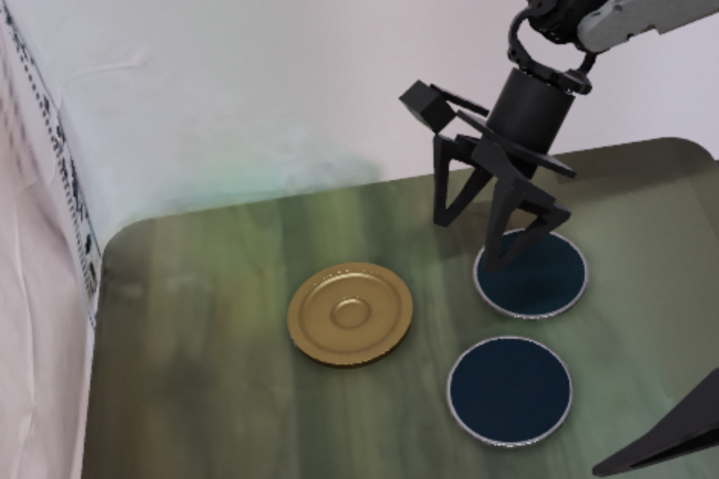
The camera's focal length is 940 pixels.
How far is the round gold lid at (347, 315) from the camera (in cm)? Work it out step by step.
Real size ≈ 11.0 cm
Edges: (286, 315), (411, 315)
Size in the image = 411 - 286 = 125 px
Distance = focal length * real size / size in the image = 940 * 11.0 / 125 = 82.7 cm
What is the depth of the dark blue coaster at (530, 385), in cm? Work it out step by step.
Real size ≈ 10.5 cm
Edges: (445, 392), (573, 392)
Size in the image = 573 - 445 = 128 px
Distance = focal length * real size / size in the image = 940 * 10.5 / 128 = 77.1 cm
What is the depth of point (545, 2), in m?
0.736
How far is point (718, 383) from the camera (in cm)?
37.4
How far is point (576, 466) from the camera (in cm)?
73.8
